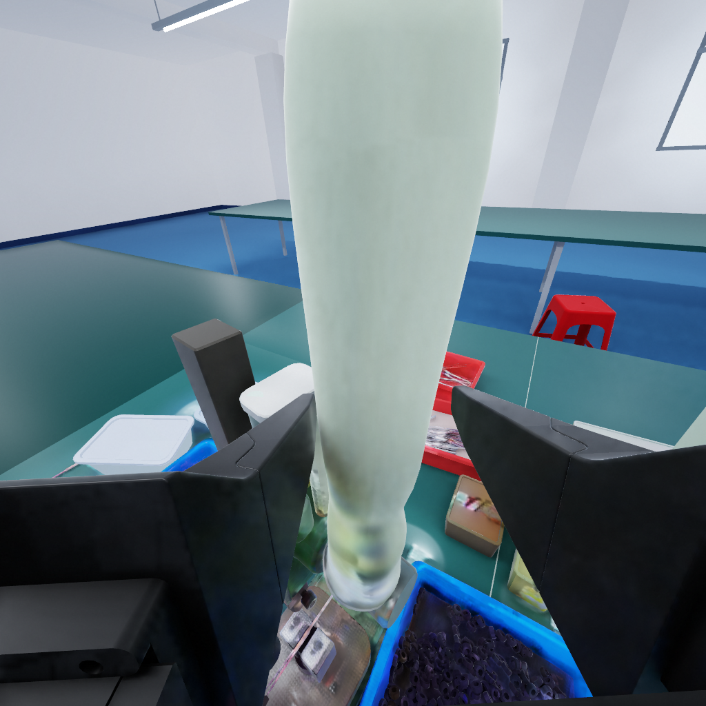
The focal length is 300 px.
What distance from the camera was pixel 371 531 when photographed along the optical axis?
0.114m

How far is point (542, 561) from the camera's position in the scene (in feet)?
0.219

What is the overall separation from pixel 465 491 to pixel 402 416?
492mm

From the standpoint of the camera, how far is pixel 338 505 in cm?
11.0

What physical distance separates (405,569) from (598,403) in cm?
75.1

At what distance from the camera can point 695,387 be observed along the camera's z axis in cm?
73.3

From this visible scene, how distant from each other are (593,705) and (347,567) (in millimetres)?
112

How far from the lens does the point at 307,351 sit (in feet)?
3.071

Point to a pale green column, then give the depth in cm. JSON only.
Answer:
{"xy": [352, 156], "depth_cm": 3.9}

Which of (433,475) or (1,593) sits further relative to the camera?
(433,475)

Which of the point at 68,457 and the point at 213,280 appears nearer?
the point at 68,457

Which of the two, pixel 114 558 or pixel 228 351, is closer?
pixel 114 558

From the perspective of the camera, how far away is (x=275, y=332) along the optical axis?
41.10 inches

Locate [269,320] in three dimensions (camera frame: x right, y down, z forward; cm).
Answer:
(-30.7, -12.1, 112.6)

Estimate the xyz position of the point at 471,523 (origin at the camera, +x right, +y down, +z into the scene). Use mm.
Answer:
(173, 248, 443)

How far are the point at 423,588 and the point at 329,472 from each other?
0.422 m

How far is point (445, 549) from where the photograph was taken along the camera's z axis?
1.496 feet

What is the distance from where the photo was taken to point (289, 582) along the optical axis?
0.668 feet
